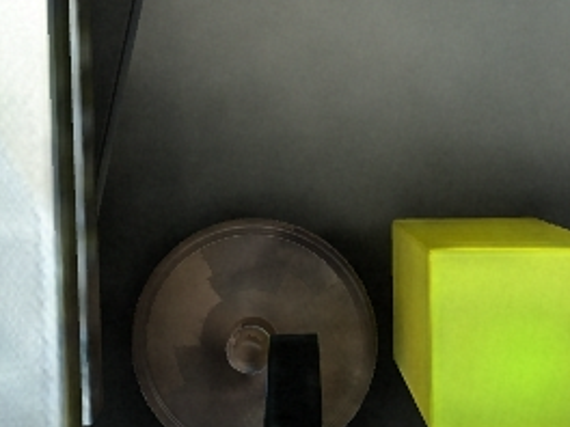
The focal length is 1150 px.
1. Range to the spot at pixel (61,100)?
18.7 cm.
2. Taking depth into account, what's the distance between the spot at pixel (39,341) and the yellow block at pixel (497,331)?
7.2 cm.
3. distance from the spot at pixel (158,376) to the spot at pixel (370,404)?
4.4 cm.
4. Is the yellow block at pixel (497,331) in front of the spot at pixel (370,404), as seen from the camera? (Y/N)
Y.
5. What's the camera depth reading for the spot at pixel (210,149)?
23.6 cm.
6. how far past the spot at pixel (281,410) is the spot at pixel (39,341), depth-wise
4.2 cm.
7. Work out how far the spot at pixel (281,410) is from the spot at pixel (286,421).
0.3 cm.
